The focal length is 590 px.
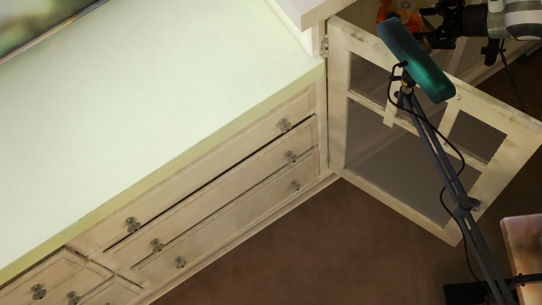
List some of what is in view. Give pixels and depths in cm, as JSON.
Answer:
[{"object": "drawer", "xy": [195, 204], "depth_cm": 155.6}]

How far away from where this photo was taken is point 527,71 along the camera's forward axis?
2.219m

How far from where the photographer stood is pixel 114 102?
52.12 inches

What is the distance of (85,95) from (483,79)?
4.934 feet

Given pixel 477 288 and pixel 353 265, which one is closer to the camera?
pixel 477 288

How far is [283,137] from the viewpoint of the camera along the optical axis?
156.1 centimetres

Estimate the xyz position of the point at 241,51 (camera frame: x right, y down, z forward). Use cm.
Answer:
(-6.6, -22.8, 134.4)

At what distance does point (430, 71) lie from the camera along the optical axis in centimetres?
92.4

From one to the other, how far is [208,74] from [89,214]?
0.398 meters

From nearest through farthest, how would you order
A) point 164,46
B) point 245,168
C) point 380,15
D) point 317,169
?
point 164,46 < point 380,15 < point 245,168 < point 317,169

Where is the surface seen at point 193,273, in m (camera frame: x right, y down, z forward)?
(-0.269, 0.417, 2.043)

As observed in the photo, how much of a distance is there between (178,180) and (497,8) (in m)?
0.815

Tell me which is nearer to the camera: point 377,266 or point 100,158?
point 100,158

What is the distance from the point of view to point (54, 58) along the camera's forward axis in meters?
1.381

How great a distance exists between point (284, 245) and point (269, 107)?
835 mm

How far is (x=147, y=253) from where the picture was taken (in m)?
1.633

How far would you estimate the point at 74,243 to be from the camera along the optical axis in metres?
1.367

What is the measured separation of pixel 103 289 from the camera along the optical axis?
66.19 inches
